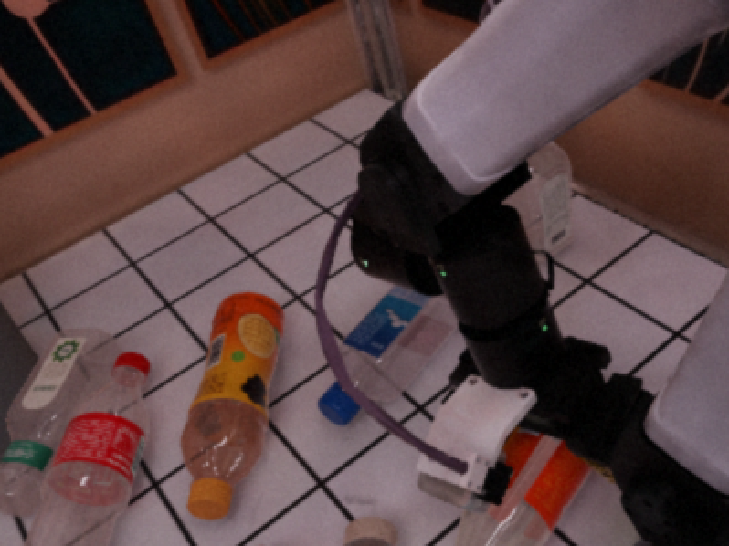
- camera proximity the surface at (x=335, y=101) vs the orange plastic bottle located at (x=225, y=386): the orange plastic bottle located at (x=225, y=386)
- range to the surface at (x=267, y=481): 0.589 m
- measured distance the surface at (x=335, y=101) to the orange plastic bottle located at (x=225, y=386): 0.599 m
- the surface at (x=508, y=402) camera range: 0.432 m
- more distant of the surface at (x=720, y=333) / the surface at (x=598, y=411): the surface at (x=598, y=411)
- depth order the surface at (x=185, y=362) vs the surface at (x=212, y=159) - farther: the surface at (x=212, y=159)
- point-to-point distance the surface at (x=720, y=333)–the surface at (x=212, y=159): 0.834 m
